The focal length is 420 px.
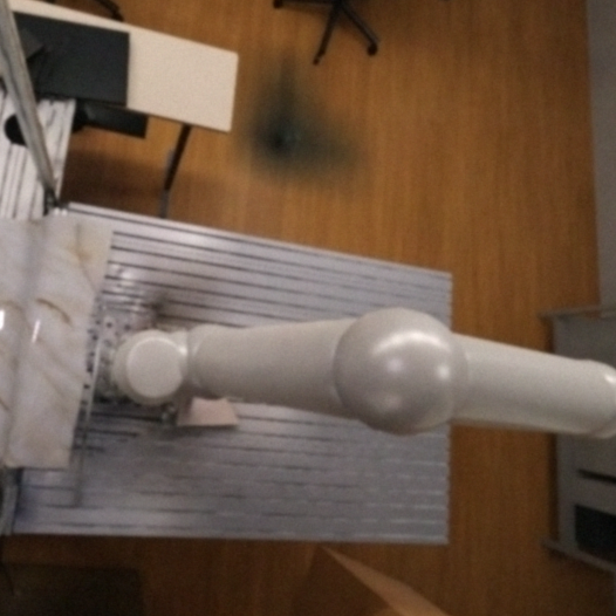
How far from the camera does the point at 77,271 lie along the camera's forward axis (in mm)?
930

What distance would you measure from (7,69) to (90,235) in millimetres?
459

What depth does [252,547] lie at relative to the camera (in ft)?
6.064

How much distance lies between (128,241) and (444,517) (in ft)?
3.891

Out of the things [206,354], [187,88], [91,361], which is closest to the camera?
[206,354]

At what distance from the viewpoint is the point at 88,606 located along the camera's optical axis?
1.281 meters

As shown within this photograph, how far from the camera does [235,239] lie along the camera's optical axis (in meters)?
1.165

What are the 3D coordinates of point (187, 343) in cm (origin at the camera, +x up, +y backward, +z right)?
(-5.8, -67.7, -21.2)

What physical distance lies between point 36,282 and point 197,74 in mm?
818

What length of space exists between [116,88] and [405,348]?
1161 mm

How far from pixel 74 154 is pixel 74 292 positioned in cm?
112.9

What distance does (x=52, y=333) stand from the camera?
885 mm

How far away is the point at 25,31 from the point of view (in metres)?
0.974

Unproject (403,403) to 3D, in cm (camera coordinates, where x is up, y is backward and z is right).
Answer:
(-8.0, -39.0, 7.2)

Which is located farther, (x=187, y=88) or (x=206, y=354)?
(x=187, y=88)

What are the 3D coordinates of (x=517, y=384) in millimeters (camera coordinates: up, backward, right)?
(-75, -484, 193)

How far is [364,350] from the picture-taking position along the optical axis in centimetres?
40.1

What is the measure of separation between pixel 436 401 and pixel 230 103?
3.958ft

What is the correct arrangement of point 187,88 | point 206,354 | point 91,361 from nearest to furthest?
point 206,354 → point 91,361 → point 187,88

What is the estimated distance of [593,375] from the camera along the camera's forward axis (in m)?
0.602

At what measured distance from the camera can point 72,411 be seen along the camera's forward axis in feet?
2.925
